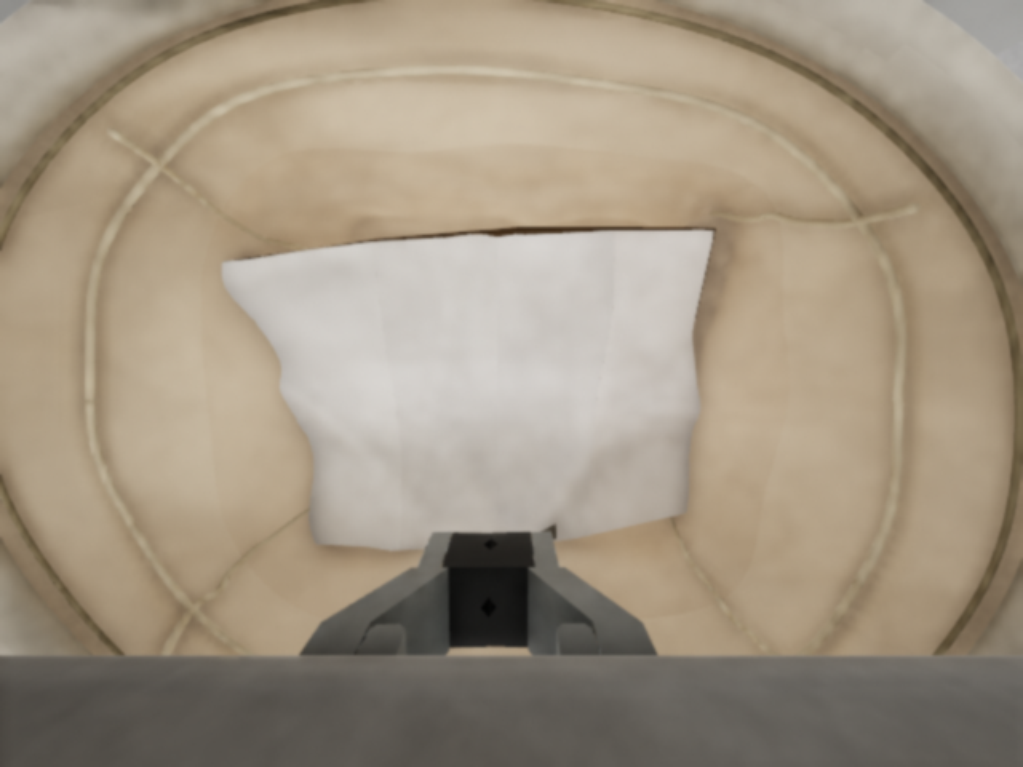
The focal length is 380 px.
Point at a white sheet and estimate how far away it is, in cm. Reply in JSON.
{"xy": [510, 427], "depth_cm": 24.4}
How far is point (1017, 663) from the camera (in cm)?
4.3
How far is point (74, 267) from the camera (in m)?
0.13
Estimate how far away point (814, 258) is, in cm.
14.4
